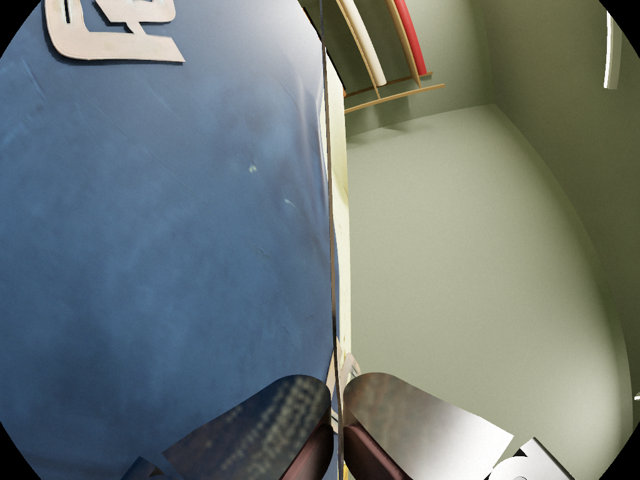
Given the surface at (x=285, y=104) and the pale interlocked template seen at (x=140, y=41), the farther one from the lens is the surface at (x=285, y=104).
A straight line from the pale interlocked template seen at (x=140, y=41) to the surface at (x=265, y=115) would be 15 centimeters long.
The 3D distance between the surface at (x=37, y=195) and the surface at (x=215, y=205) comes to 11 centimeters.
The surface at (x=265, y=115) is at a depth of 23 centimeters.
Going straight from the surface at (x=119, y=64) to the surface at (x=190, y=19) covers 10 centimeters.
